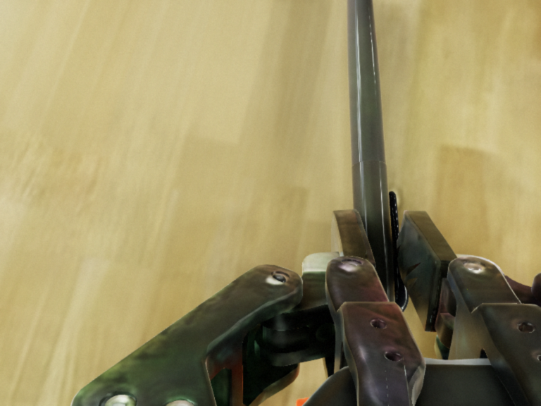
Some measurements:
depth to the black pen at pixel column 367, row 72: 19 centimeters.
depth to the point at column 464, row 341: 11 centimeters.
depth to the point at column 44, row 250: 18 centimeters.
